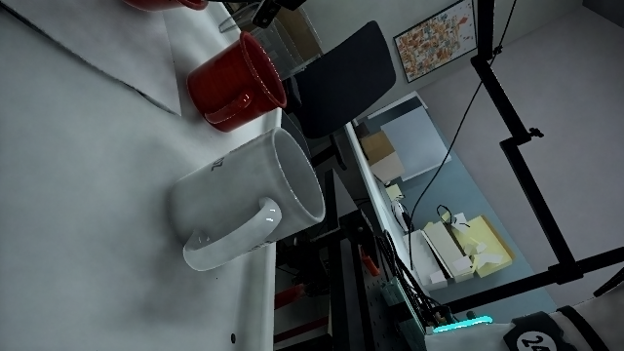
In this picture, how far from the camera is point (494, 295) in cm? No need to be exact. Spell it out. -> seventy-five centimetres
what is distance of point (378, 290) to the camera
In cm, please. No need to be exact. Spell it out. -> forty-five centimetres
How far off is point (354, 105) from whoever took this picture in cm? No need to be exact. Spell it out. -> one hundred seventy-nine centimetres
Range to the red mug at (249, 82) in cm? No need to be exact. Spell it out. -> thirty-three centimetres
Camera-to-white mug at (221, 221) range in cm? No need to be exact. Spell it out. -> twenty-three centimetres
Depth of point (605, 332) from the viewer in cm? No need to be exact. Spell it out. -> thirty-one centimetres
